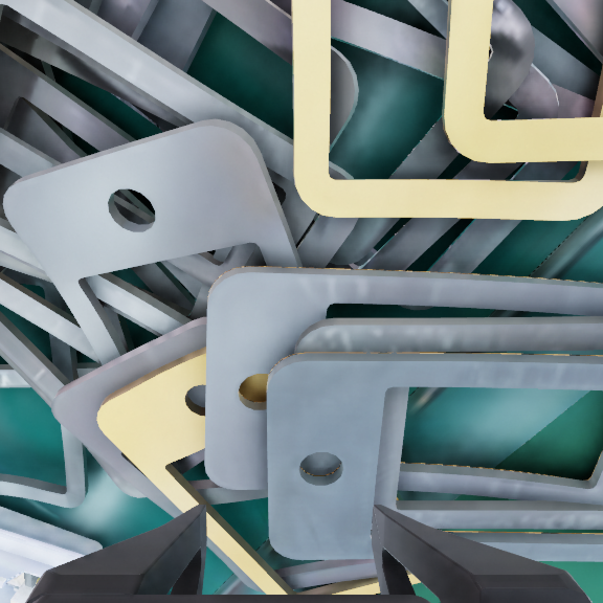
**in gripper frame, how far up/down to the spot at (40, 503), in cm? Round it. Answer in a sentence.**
It's 8 cm down.

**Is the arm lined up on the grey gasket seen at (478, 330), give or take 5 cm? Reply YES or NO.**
NO.

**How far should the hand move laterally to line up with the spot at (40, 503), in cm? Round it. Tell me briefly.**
15 cm left, more or less.

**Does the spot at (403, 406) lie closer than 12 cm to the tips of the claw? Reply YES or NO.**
YES.

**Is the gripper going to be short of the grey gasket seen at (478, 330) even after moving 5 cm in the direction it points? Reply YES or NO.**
NO.

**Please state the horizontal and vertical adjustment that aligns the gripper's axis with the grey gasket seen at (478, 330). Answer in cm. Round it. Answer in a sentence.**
Go 6 cm right and 6 cm up.

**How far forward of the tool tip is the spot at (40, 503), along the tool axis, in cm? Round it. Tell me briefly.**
Roughly 15 cm ahead of the tips.

